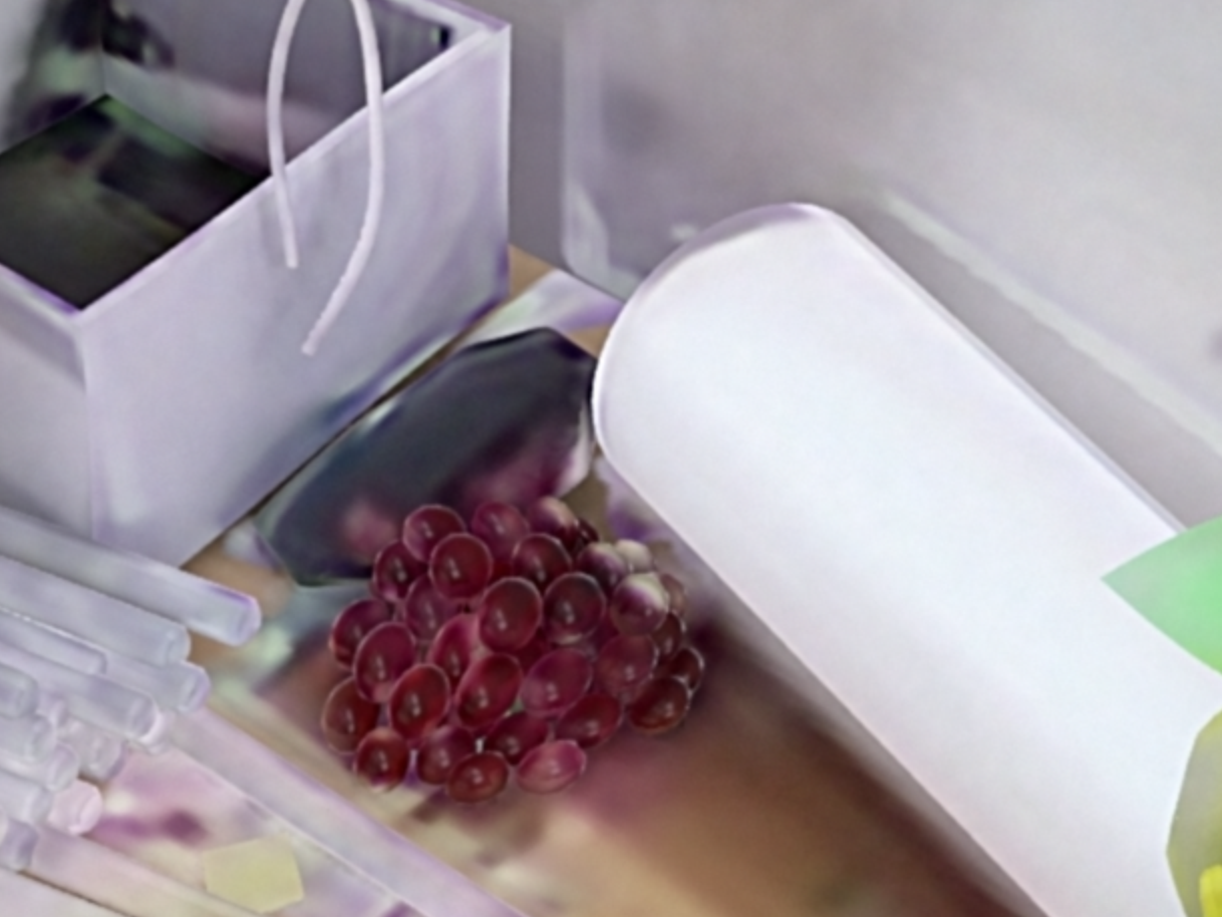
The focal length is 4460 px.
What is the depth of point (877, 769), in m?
0.625
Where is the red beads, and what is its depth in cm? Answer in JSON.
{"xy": [582, 629], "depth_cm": 62.9}
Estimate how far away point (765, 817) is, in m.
0.616
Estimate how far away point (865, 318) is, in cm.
62.2
